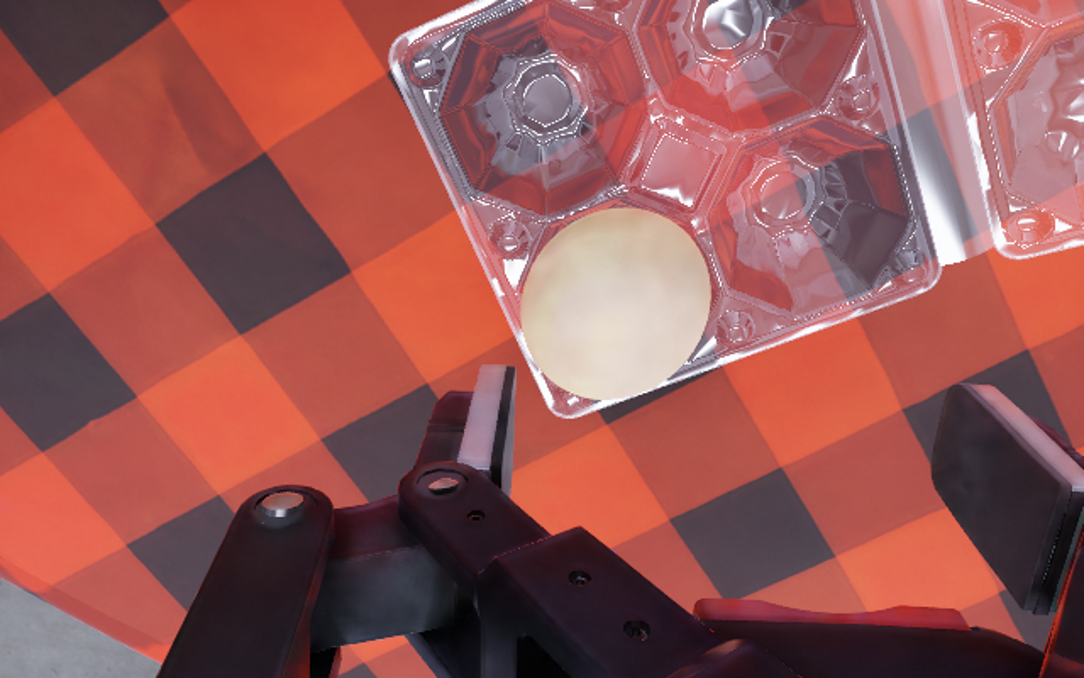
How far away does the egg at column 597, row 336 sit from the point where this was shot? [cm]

Around 18.3 cm.

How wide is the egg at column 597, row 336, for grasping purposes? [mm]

Just about 48 mm.

